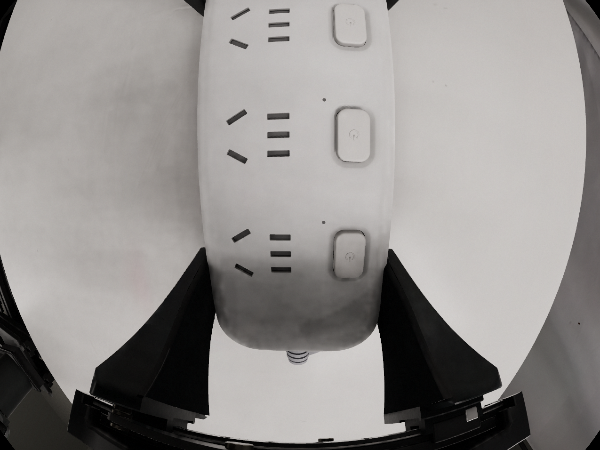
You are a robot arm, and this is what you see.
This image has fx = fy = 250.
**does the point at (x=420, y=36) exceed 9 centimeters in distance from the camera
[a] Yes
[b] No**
a

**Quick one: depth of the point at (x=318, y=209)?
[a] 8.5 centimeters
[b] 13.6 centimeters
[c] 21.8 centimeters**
a

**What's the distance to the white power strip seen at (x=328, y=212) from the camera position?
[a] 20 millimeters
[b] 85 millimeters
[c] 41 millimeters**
b

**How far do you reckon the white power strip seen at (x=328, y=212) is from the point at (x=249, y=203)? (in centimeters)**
2.8 centimeters

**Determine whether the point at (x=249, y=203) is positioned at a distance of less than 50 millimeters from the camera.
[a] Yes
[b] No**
b

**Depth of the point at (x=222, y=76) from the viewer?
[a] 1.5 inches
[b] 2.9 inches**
b

